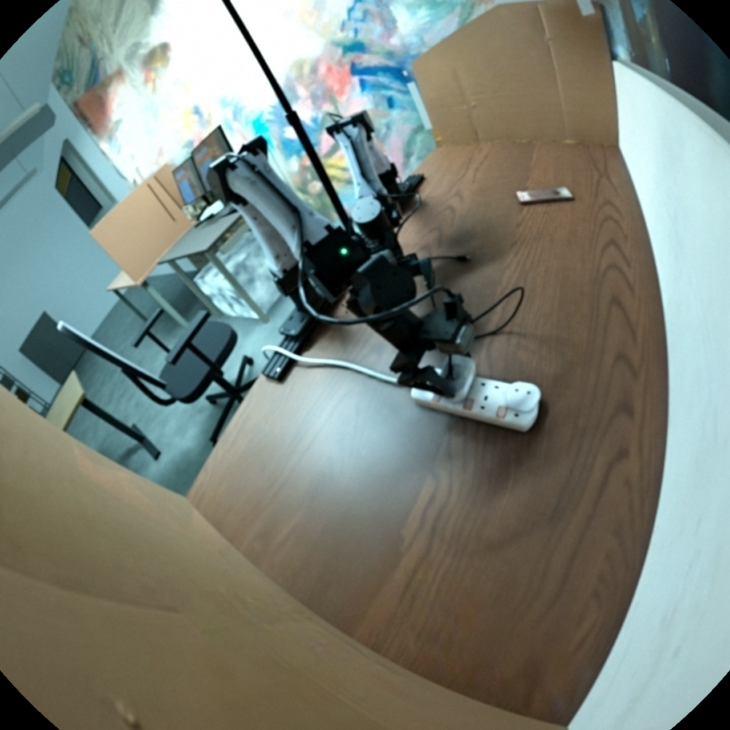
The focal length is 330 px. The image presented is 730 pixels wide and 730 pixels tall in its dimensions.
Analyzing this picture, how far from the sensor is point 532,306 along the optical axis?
1.863ft

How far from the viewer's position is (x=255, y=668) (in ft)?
0.618

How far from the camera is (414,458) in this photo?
1.625ft

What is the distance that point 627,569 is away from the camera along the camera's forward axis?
0.267 m

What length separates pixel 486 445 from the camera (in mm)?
460

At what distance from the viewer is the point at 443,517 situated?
0.423m

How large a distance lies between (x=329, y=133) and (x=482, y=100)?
869 mm

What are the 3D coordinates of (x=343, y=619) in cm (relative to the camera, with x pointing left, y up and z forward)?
(3.2, -37.1, 37.9)

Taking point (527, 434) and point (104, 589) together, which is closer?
point (104, 589)

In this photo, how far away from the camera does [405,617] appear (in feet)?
1.157

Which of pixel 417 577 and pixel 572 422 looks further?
pixel 572 422

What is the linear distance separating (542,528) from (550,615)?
0.122m

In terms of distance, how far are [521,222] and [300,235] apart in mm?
615

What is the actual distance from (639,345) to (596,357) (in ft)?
0.297

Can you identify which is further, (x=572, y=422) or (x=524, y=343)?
(x=524, y=343)

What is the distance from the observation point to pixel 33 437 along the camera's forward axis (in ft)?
0.926

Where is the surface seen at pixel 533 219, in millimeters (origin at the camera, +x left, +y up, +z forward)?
(-435, 376, 713)
